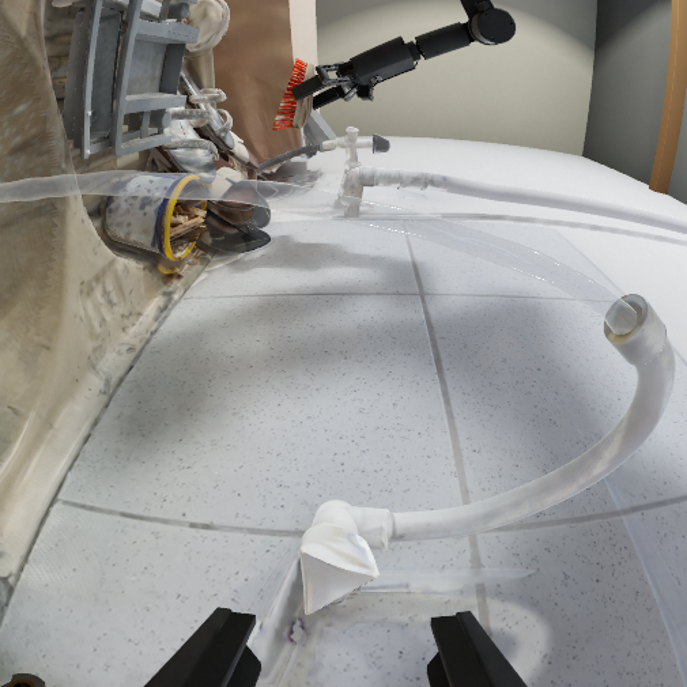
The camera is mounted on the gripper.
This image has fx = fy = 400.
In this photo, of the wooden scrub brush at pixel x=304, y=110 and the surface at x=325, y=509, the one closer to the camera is the surface at x=325, y=509.
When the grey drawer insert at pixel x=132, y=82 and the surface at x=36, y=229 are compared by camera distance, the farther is the grey drawer insert at pixel x=132, y=82.
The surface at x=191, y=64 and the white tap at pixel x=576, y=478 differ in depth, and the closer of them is the white tap at pixel x=576, y=478.
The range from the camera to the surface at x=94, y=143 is 34.0 centimetres.
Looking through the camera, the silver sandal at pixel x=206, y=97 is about 59.3 centimetres away.
